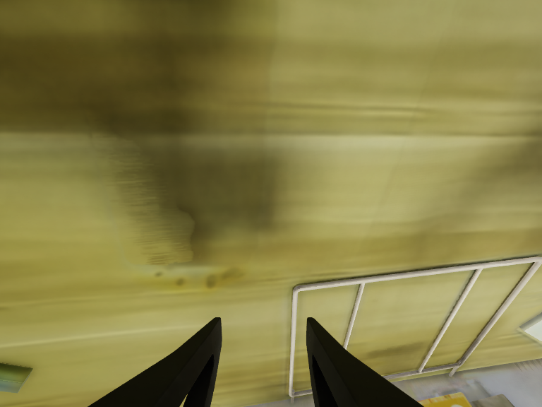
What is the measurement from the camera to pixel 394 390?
0.053 meters

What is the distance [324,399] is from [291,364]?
0.203 metres

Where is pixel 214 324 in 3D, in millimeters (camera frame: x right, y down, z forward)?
(-24, 51, 94)

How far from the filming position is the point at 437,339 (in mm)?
275

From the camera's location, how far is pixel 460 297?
0.785ft

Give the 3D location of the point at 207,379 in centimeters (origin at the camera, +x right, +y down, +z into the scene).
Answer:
(-2.5, 6.8, 8.6)

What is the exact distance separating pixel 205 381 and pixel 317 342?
0.152ft

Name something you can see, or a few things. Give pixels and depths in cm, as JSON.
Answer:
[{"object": "white wire rack", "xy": [295, 299], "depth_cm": 19.8}]

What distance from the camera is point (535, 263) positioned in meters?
0.226

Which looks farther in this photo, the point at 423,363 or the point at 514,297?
the point at 423,363

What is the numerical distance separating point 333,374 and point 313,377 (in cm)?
3.1

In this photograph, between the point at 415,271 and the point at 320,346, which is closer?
the point at 320,346

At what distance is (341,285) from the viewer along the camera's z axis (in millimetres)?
198

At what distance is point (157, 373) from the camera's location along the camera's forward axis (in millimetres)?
60

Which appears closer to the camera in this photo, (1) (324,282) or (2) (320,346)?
(2) (320,346)

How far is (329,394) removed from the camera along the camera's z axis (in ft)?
0.270

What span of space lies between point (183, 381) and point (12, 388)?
260 mm

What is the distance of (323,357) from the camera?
7.4 centimetres
